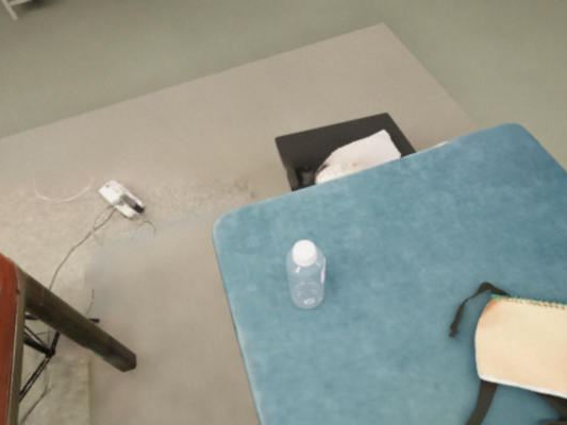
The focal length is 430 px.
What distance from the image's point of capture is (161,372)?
151.5 centimetres

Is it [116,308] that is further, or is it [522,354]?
[116,308]

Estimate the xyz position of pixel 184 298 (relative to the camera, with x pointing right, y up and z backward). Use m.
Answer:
(-0.383, -0.331, -1.670)

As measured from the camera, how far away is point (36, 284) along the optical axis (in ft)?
3.449

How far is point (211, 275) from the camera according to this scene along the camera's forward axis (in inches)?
67.49

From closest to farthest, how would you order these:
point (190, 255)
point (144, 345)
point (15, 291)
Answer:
point (15, 291) < point (144, 345) < point (190, 255)

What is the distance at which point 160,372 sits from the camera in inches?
59.68

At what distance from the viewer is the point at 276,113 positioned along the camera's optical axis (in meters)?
2.213

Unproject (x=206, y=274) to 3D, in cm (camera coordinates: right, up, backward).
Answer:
(-30.5, -24.7, -171.9)

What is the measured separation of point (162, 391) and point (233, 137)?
3.943ft

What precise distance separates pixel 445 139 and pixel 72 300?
5.734 feet

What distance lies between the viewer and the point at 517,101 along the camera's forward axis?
2.086 m

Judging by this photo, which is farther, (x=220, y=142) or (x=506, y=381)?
(x=220, y=142)

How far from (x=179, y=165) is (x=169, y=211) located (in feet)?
0.899

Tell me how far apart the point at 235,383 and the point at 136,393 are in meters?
0.344

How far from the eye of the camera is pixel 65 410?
1474mm

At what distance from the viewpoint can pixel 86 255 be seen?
6.004 ft
